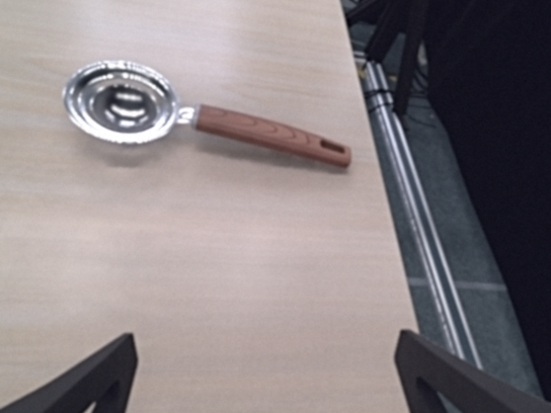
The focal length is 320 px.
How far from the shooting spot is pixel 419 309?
0.910 meters

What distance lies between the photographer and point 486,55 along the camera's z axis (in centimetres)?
109.8

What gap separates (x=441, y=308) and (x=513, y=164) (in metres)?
0.469

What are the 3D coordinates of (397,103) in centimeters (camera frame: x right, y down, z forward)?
(43.5, -36.3, 123.0)

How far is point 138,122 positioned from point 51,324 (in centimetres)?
14.6

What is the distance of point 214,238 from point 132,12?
0.235m

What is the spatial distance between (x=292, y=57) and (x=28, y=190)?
0.246 meters

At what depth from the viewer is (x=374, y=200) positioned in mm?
249

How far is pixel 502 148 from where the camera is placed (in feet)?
3.304

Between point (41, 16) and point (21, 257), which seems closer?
point (21, 257)

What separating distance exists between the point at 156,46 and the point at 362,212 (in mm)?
223

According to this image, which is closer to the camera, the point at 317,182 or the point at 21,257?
the point at 21,257

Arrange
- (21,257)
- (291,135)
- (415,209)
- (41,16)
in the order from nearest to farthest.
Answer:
1. (21,257)
2. (291,135)
3. (41,16)
4. (415,209)

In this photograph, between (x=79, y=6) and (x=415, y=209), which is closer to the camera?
(x=79, y=6)

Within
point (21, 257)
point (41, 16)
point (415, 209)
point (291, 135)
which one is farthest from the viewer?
point (415, 209)

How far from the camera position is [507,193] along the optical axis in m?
0.971

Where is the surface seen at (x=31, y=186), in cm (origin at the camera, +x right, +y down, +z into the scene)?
(-15.4, -1.1, 19.1)

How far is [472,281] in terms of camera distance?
100.0 cm

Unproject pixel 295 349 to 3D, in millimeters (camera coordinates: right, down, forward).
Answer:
(10, 85, 178)

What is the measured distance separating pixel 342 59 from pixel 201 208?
0.723 ft

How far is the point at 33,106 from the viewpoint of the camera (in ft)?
0.724

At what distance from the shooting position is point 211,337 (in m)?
0.171

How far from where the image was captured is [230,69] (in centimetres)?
28.7
